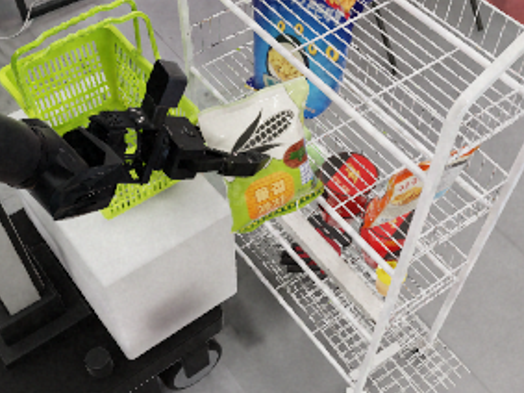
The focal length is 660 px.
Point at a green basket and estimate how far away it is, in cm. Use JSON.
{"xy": [112, 39], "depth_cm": 136.4}
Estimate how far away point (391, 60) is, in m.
2.358
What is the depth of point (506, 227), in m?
2.012
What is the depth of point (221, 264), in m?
1.431
